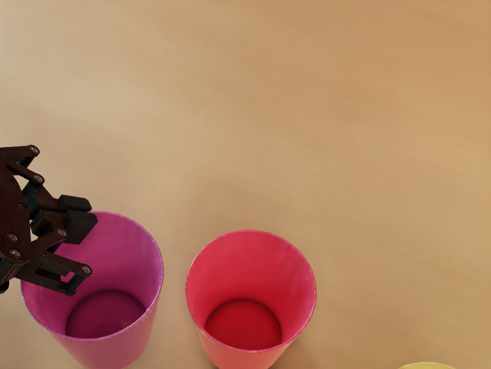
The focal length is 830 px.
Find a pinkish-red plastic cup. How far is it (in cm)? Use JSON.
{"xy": [240, 307], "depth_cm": 54.9}
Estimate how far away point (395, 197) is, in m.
0.601
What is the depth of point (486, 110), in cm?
64.5
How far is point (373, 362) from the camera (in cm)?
53.9
